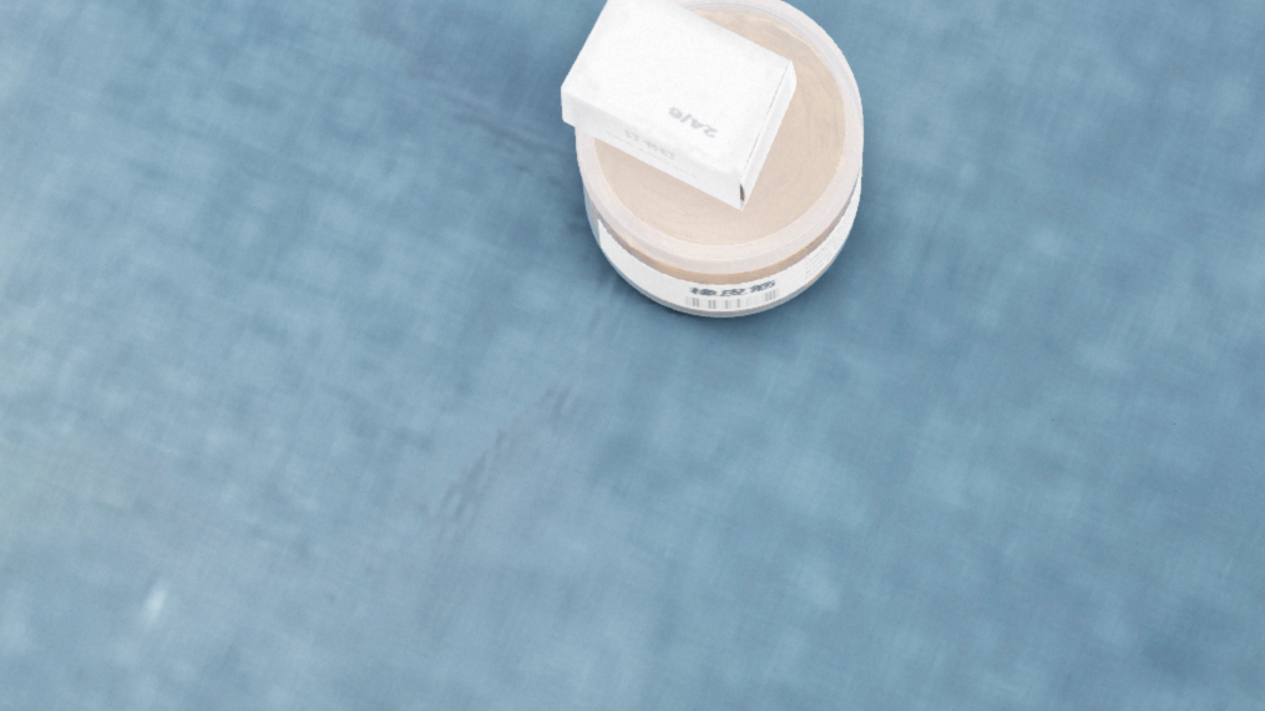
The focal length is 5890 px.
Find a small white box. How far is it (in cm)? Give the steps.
Pixel: (639, 94)
Edges: (584, 43), (773, 139)
Size in the image = √((773 - 584)² + (139 - 43)²) = 212 px
Physical size ≈ 6.0 cm
Distance = focal length · physical size / size in the image = 5890 · 6.0 / 212 = 166.7 cm
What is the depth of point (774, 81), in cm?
166.5
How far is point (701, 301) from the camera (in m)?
1.73
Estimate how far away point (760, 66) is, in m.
1.67
